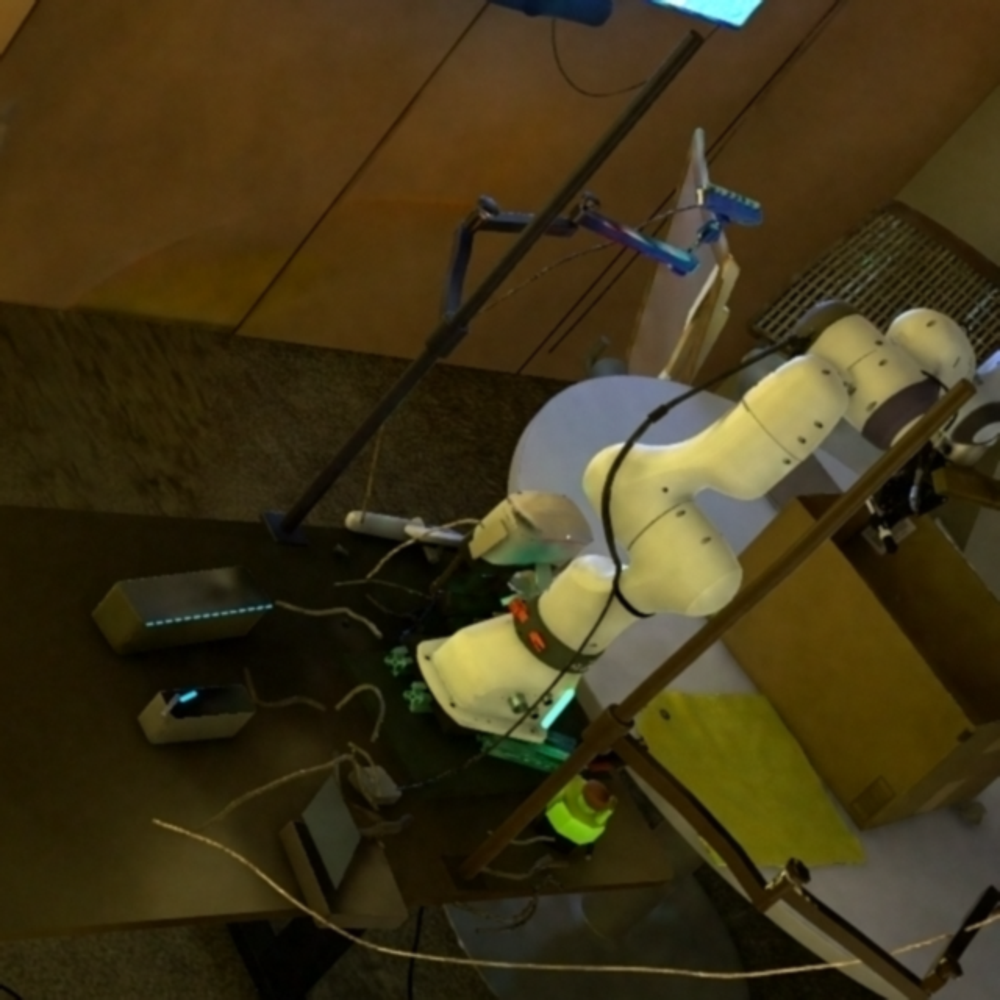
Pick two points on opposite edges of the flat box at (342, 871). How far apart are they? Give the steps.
Physical span ~ 16.9 cm
Opposite edges: (313, 800), (365, 927)
Span in pixels = sqrt((365 - 313)**2 + (927 - 800)**2) = 137 px
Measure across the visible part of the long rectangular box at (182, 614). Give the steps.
Physical span ~ 8.7 cm
Opposite edges: (176, 575), (187, 643)
Span in pixels = sqrt((187 - 176)**2 + (643 - 575)**2) = 69 px
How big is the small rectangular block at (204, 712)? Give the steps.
Physical span ~ 14.9 cm
Opposite edges: (137, 719), (256, 708)
Span in pixels = sqrt((256 - 137)**2 + (719 - 708)**2) = 120 px
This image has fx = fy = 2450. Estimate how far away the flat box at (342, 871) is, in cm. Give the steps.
Distance = focal length * physical span / span in pixels = 2450 * 16.9 / 137 = 302.2 cm
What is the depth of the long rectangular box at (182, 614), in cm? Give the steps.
Distance = focal length * physical span / span in pixels = 2450 * 8.7 / 69 = 308.9 cm
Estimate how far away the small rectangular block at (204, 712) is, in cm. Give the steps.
Distance = focal length * physical span / span in pixels = 2450 * 14.9 / 120 = 304.2 cm
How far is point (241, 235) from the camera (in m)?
4.83
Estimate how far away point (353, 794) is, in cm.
305.5
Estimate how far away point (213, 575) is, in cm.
307.6
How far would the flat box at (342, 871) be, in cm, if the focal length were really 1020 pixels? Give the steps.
Distance = focal length * physical span / span in pixels = 1020 * 16.9 / 137 = 125.8 cm
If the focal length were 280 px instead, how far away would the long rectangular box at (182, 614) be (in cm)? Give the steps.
Distance = focal length * physical span / span in pixels = 280 * 8.7 / 69 = 35.3 cm
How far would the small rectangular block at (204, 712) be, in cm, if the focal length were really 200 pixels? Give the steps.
Distance = focal length * physical span / span in pixels = 200 * 14.9 / 120 = 24.8 cm
